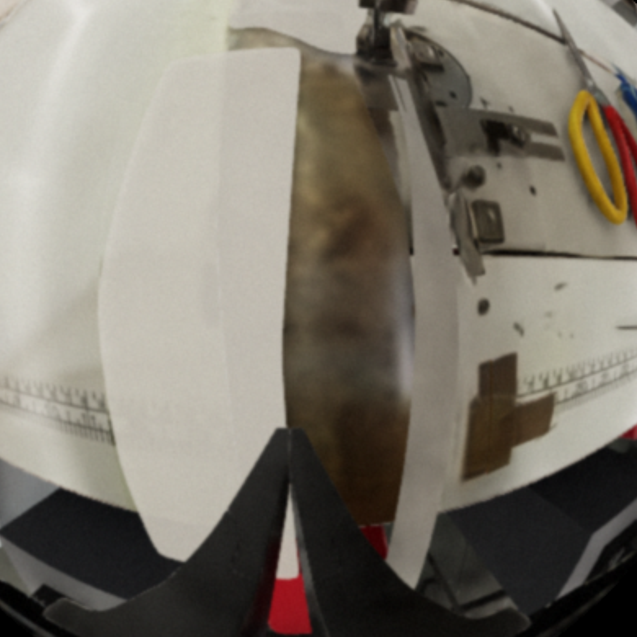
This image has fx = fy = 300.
Input: How far from the camera would you say the white fabric panel at (x=188, y=330) is in mm? Just the number.
Output: 97
Input: What's the depth to the scissors at (x=614, y=213) in mm? Just the number.
Output: 103
Input: Could you work out the distance between the scissors at (x=614, y=213) and the white fabric panel at (x=188, y=330) in mm? Just the number.
Output: 216
Input: Depth reading at pixel (x=422, y=379) in mm? Just the number.
Output: 103
